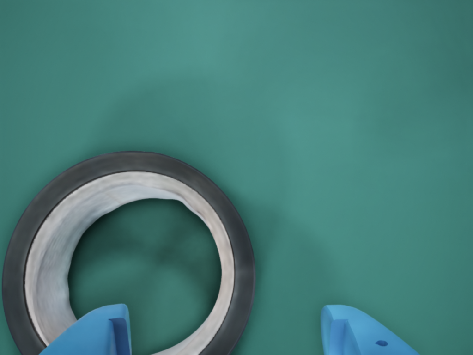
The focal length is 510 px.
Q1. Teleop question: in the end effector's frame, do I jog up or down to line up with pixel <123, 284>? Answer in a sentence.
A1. To aim directly at pixel <123, 284>, the end effector must shift, in its own frame, down.

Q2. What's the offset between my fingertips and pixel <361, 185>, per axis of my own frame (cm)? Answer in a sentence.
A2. The move is 3.1 cm right, 0.8 cm up and 4.3 cm forward.

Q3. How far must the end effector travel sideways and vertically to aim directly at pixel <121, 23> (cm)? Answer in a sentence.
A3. The move is 3.1 cm left and 4.6 cm up.

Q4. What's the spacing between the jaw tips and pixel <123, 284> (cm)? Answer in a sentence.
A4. It measures 4.4 cm.

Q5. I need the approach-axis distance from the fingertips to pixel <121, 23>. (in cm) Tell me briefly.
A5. Roughly 6.5 cm ahead of the tips.

